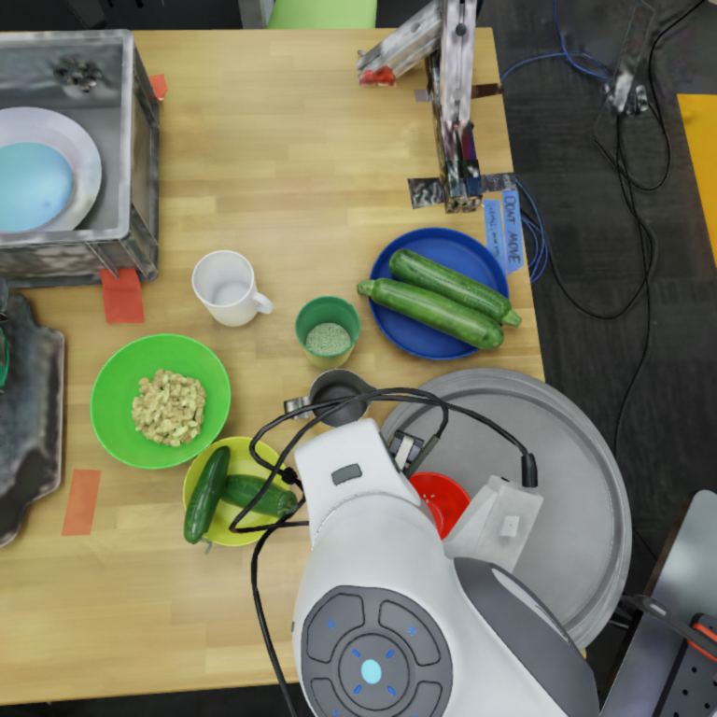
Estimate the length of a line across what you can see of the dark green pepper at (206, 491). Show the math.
Actual size ≈ 10.8 cm
Opposite edges: (195, 544), (215, 449)
Size in pixels = √((215 - 195)² + (544 - 449)²) = 97 px
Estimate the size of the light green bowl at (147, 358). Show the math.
Actual size ≈ 15.8 cm
Opposite edges: (89, 401), (230, 401)
Size in pixels = 230 - 89 = 141 px
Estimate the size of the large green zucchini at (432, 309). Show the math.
Actual size ≈ 18.9 cm
Opposite edges: (365, 280), (503, 340)
Size in pixels = √((503 - 365)² + (340 - 280)²) = 150 px
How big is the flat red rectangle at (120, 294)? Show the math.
Actual size ≈ 7.0 cm
Opposite edges: (118, 268), (124, 322)
Size in pixels = √((124 - 118)² + (322 - 268)²) = 54 px
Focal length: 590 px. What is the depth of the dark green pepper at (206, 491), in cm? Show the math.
Distance = focal length · actual size / size in pixels = 590 · 10.8 / 97 = 65.7 cm
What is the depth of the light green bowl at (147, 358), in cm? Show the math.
Distance = focal length · actual size / size in pixels = 590 · 15.8 / 141 = 66.1 cm
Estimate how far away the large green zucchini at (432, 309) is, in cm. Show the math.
Distance = focal length · actual size / size in pixels = 590 · 18.9 / 150 = 74.3 cm
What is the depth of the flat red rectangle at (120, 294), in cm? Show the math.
Distance = focal length · actual size / size in pixels = 590 · 7.0 / 54 = 76.5 cm
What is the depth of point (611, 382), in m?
1.562
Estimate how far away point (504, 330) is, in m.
0.784
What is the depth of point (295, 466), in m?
0.725
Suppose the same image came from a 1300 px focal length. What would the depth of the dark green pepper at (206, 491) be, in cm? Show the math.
Distance = focal length · actual size / size in pixels = 1300 · 10.8 / 97 = 144.7 cm
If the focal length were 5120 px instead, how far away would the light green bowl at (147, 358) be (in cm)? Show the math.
Distance = focal length · actual size / size in pixels = 5120 · 15.8 / 141 = 573.7 cm
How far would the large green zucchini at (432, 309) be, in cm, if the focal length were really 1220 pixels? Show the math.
Distance = focal length · actual size / size in pixels = 1220 · 18.9 / 150 = 153.7 cm
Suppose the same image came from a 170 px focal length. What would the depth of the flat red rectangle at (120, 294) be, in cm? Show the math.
Distance = focal length · actual size / size in pixels = 170 · 7.0 / 54 = 22.0 cm
